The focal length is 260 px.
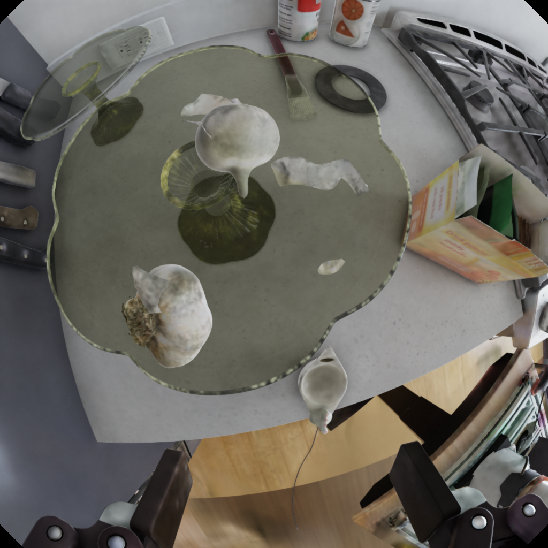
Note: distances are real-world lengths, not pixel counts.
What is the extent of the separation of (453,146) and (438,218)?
0.215 m

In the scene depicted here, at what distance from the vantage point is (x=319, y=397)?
0.770 feet

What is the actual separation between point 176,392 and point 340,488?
140.2cm

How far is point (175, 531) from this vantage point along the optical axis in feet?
0.161

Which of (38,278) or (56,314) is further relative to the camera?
(56,314)

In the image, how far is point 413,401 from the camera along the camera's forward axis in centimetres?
66.0

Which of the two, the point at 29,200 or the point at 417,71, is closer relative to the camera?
the point at 29,200

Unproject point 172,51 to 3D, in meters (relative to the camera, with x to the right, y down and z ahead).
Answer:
(-0.192, -0.421, 0.326)

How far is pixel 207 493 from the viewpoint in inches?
40.91

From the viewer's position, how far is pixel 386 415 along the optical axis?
42.99 inches

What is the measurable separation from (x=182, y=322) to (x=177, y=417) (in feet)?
0.701

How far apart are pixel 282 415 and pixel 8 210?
1.342 ft

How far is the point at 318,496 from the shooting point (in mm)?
1034

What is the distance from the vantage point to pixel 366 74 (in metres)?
0.306

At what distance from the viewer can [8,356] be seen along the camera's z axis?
0.161 meters

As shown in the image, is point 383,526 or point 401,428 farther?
point 401,428

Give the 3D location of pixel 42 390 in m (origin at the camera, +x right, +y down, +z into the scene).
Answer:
(-0.279, 0.140, 0.194)
